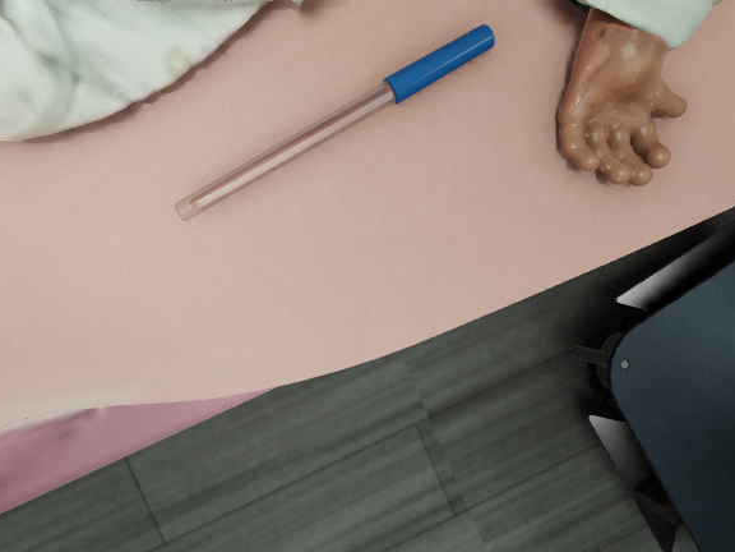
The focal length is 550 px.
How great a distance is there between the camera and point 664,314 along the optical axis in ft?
2.48

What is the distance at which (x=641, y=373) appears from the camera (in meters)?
0.75

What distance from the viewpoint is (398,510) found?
0.97 meters

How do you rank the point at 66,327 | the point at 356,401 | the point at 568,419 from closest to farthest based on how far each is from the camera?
1. the point at 66,327
2. the point at 356,401
3. the point at 568,419

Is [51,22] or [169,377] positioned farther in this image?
[169,377]

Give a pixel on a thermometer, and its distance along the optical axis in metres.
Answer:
(401, 86), 0.186 metres

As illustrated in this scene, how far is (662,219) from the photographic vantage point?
214 mm

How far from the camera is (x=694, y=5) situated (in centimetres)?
17.5

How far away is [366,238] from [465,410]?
848 millimetres

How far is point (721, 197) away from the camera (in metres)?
0.22

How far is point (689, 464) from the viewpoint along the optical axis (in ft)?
2.51

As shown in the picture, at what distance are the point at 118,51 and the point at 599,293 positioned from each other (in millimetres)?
1004

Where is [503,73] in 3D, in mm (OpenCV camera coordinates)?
(49, -74, 203)

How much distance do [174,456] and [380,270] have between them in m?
0.83

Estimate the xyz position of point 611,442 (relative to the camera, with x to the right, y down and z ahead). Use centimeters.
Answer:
(37.8, 25.9, 87.7)

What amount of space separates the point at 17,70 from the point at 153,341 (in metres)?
0.09

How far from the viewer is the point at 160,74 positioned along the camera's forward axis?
0.556 ft

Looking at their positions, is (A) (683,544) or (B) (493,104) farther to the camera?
(A) (683,544)
